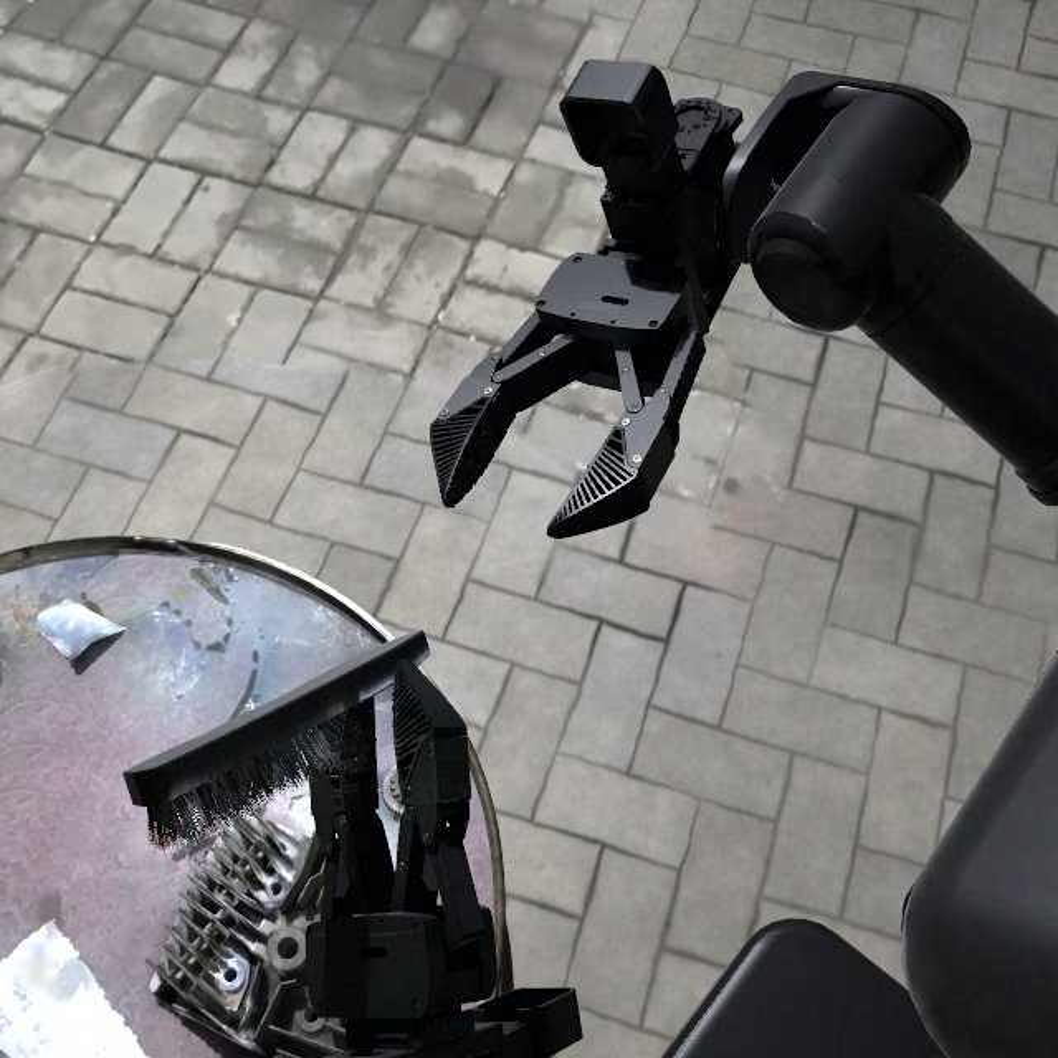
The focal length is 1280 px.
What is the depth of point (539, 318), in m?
0.698
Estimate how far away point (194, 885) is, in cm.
84.5
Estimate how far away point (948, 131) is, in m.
0.689
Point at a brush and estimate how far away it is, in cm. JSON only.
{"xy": [233, 761], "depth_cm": 56.1}
